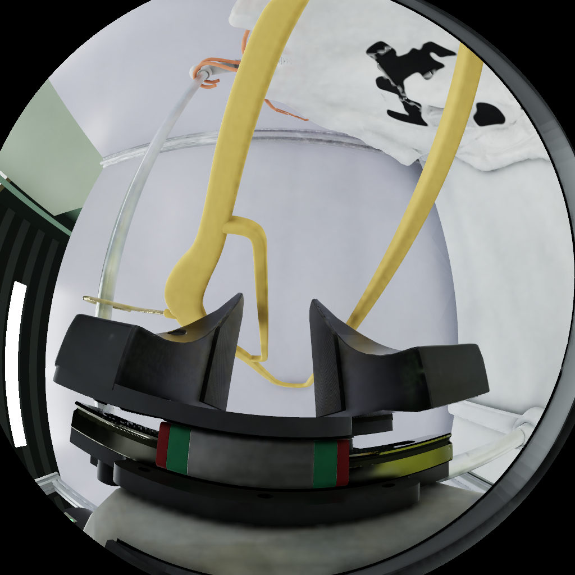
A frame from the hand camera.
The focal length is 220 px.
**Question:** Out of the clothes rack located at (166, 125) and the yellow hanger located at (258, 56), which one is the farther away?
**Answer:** clothes rack

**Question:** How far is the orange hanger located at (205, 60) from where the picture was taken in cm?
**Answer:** 19.7

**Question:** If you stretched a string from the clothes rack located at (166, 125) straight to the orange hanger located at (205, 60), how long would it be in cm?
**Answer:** 17.4

